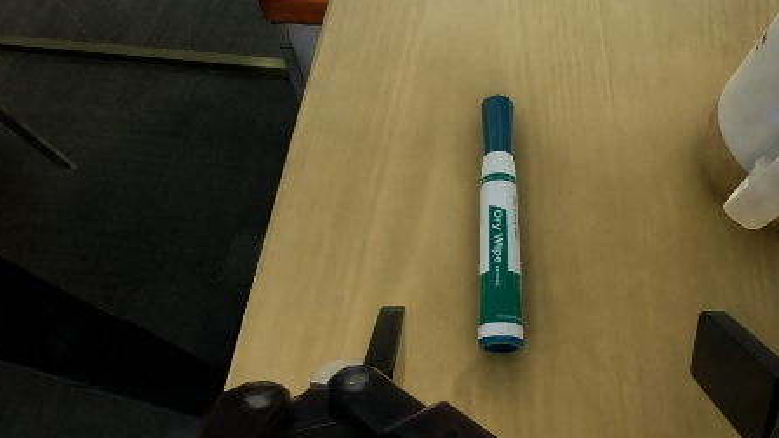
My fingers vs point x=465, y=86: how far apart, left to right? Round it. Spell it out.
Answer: two centimetres left
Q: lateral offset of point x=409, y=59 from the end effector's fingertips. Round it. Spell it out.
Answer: five centimetres left
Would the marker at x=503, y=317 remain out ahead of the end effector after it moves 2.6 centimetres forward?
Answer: yes
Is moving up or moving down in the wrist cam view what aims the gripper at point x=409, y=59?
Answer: up
